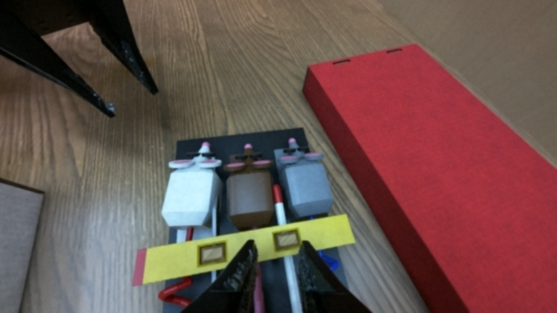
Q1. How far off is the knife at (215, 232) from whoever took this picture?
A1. About 0.14 m.

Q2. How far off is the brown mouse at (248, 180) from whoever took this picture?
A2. About 0.16 m.

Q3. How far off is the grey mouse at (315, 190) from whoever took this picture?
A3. About 0.16 m.

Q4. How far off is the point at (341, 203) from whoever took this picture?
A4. About 0.20 m.

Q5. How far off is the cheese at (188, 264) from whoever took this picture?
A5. About 0.12 m.

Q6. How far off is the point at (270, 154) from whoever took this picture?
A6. About 0.21 m.

